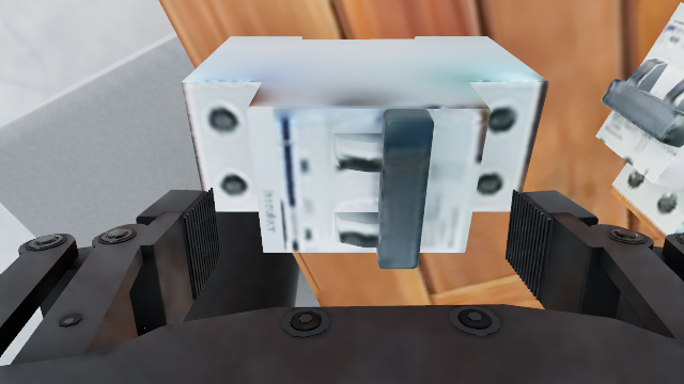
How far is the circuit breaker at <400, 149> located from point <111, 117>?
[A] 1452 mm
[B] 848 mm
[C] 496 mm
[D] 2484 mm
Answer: [C]
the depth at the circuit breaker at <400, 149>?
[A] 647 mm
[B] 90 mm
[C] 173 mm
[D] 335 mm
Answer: [B]
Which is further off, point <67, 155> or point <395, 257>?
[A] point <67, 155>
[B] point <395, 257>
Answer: [A]
